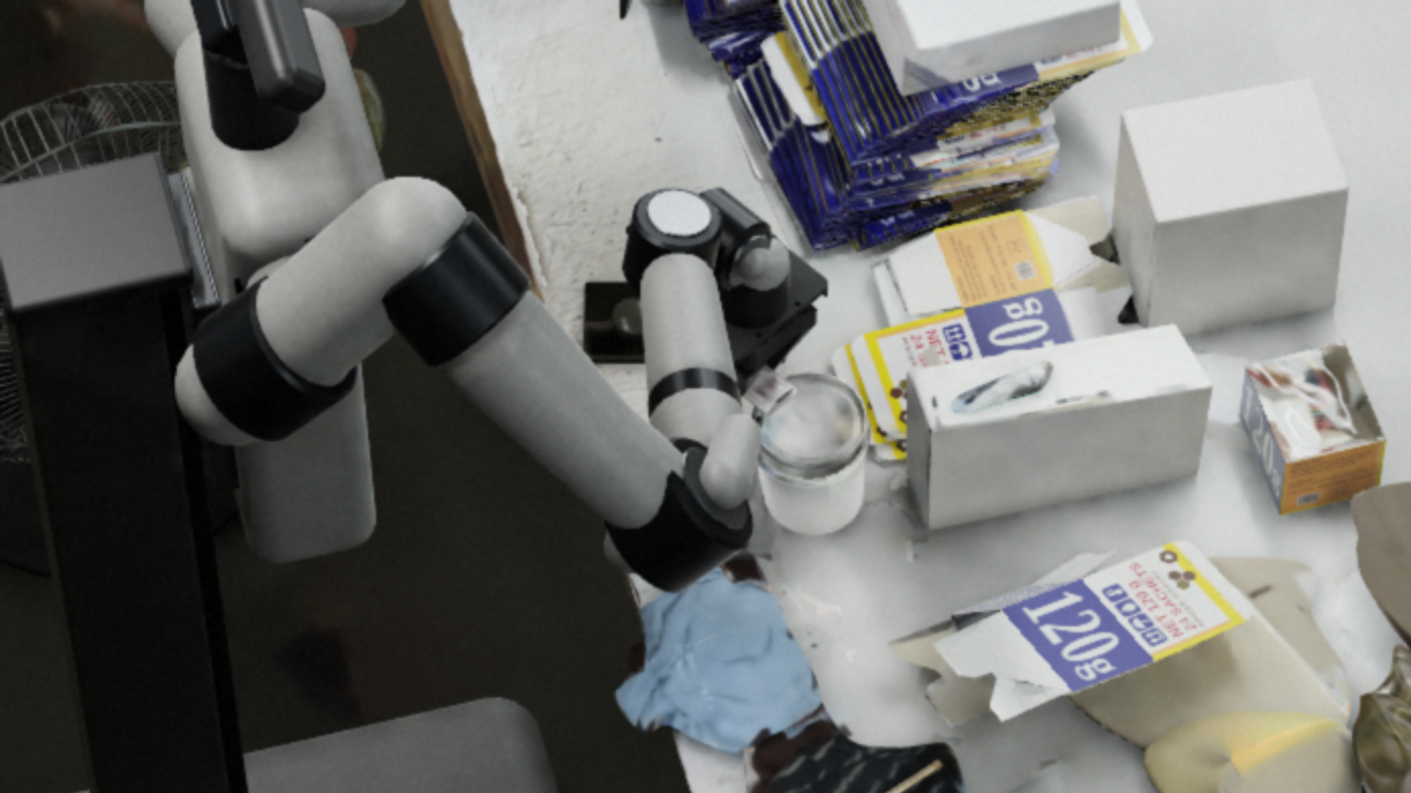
The estimated length of the white box @ column 1044, row 444 is 0.23 metres.
The 3D distance between the white block @ column 1206, row 177 and the dark striped rag @ column 830, row 771 comes to 0.54 metres.
